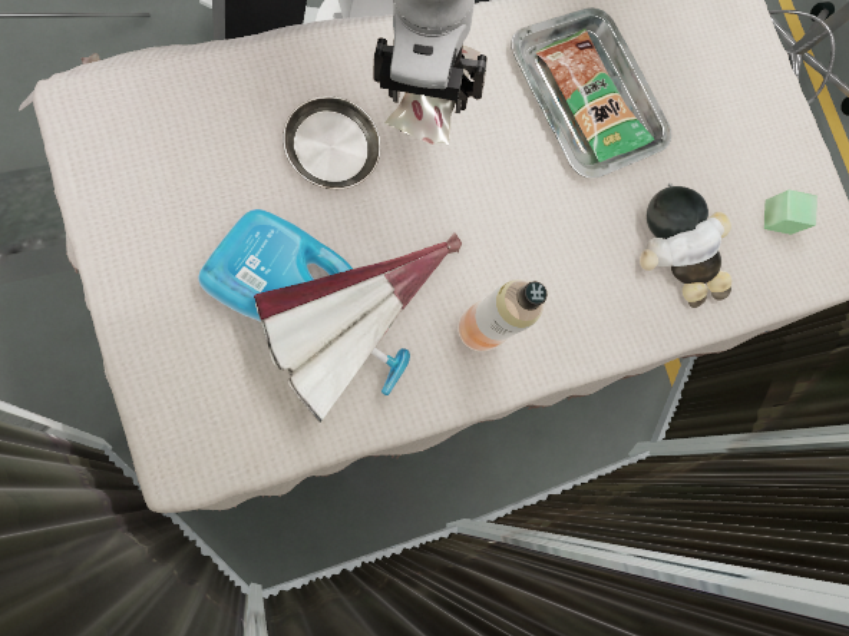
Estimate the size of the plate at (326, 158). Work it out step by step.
True size ~ 14.0 cm
Edges: (282, 142), (379, 142)
Size in pixels = 379 - 282 = 97 px
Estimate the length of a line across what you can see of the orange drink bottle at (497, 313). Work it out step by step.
True size ~ 5.8 cm
Edges: (486, 296), (512, 334)
Size in pixels = sqrt((512 - 486)**2 + (334 - 296)**2) = 46 px
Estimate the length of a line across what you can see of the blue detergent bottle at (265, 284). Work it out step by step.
True size ~ 13.5 cm
Edges: (245, 315), (302, 229)
Size in pixels = sqrt((302 - 245)**2 + (315 - 229)**2) = 103 px
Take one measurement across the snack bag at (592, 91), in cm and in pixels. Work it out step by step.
True size ~ 20.6 cm
Edges: (562, 40), (627, 151)
Size in pixels = sqrt((627 - 562)**2 + (151 - 40)**2) = 129 px
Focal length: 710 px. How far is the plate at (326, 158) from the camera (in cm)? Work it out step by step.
Depth = focal length * true size / size in pixels = 710 * 14.0 / 97 = 102.5 cm
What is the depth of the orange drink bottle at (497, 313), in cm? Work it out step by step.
Depth = focal length * true size / size in pixels = 710 * 5.8 / 46 = 89.5 cm
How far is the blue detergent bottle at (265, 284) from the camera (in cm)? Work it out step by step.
Depth = focal length * true size / size in pixels = 710 * 13.5 / 103 = 93.1 cm
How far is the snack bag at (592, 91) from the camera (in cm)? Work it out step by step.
Depth = focal length * true size / size in pixels = 710 * 20.6 / 129 = 113.4 cm
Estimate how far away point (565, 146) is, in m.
1.092
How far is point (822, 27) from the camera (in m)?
1.910
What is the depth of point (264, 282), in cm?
91.4
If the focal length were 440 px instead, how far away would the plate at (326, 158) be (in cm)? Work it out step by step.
Depth = focal length * true size / size in pixels = 440 * 14.0 / 97 = 63.5 cm
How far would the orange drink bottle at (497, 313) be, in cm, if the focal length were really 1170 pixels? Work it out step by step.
Depth = focal length * true size / size in pixels = 1170 * 5.8 / 46 = 147.5 cm
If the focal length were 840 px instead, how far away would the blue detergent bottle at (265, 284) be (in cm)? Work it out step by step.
Depth = focal length * true size / size in pixels = 840 * 13.5 / 103 = 110.1 cm
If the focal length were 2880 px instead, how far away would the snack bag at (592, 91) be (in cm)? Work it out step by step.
Depth = focal length * true size / size in pixels = 2880 * 20.6 / 129 = 459.9 cm
